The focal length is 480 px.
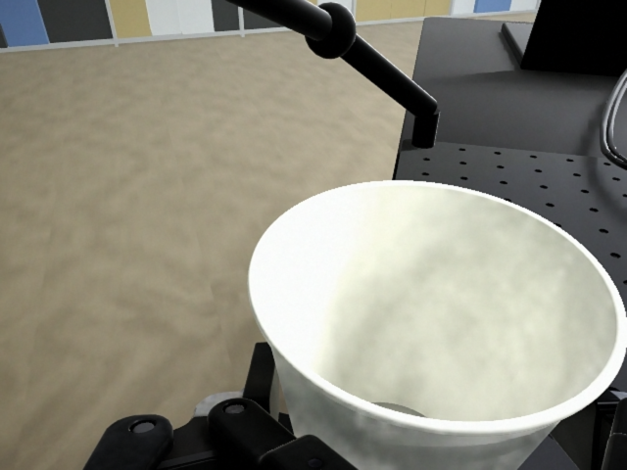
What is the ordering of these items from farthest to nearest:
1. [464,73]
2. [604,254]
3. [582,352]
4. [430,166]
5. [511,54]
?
1. [511,54]
2. [464,73]
3. [430,166]
4. [604,254]
5. [582,352]

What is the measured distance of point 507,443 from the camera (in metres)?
0.097

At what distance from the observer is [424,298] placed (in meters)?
0.177

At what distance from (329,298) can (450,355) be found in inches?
2.08

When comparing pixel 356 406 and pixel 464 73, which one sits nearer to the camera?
pixel 356 406

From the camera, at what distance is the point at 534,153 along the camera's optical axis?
1.407ft

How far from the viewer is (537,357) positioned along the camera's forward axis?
14.5 centimetres

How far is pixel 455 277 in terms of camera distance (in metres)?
0.168

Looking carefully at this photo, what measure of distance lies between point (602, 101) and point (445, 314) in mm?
547

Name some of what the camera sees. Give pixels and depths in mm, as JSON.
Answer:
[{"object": "white paper cup", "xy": [482, 352], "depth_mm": 170}]

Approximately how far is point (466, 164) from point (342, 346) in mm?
273

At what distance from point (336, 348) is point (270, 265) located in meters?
0.063

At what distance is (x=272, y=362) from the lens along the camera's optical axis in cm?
13.6

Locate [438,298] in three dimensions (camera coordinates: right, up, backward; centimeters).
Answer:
(4.5, -2.3, -17.5)

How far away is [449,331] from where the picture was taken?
178mm

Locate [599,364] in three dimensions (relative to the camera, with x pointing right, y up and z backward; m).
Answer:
(0.063, -0.029, -0.107)

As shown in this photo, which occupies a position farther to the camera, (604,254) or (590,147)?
(590,147)

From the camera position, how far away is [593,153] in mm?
463
